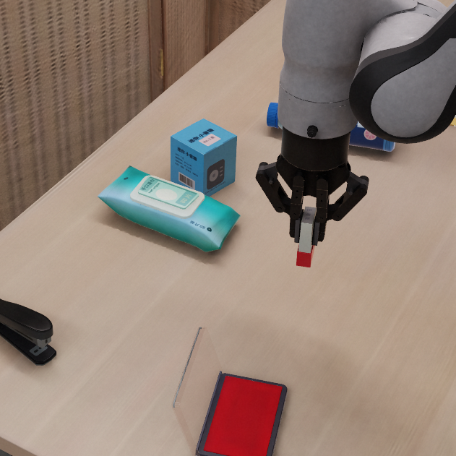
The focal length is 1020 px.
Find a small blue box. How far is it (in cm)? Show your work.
Location: (211, 157)
Edge pixels: (170, 157), (236, 157)
Apparent size = 236 - 170 = 66 px
Physical size ≈ 9.7 cm
Distance from the camera = focal length * physical size / apparent size = 1020 * 9.7 / 66 = 149.9 cm
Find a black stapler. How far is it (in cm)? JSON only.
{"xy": [34, 339], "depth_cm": 123.3}
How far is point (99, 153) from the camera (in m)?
1.605
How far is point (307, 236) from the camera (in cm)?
120.4
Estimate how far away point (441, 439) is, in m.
1.151
